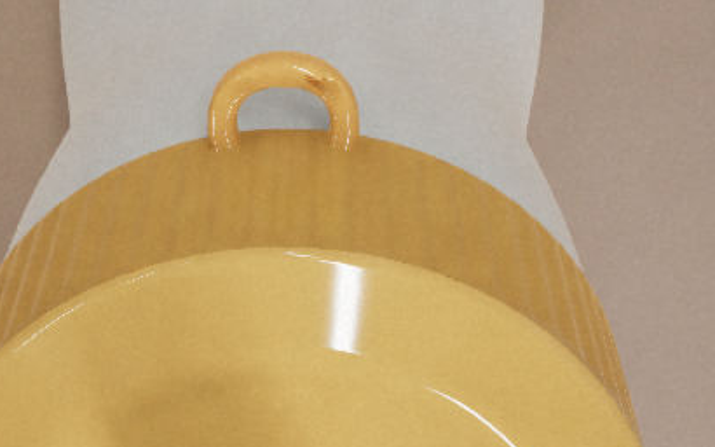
dist the surface at (649, 385) to the surface at (304, 208):
7.9 inches.
dist the surface at (288, 203) to the surface at (166, 65):
1.3 inches.
dist the surface at (679, 425) to the surface at (135, 41):
7.0 inches.
the surface at (288, 203) observed depth:
4.0 inches.
the surface at (679, 425) distance to camera:
11.6 inches.
more distant: the surface at (649, 385) or the surface at (135, 41):
The surface at (649, 385).
camera range to the surface at (304, 208):
4.0 inches.
the surface at (14, 357) or the surface at (166, 65) in front:
The surface at (14, 357).
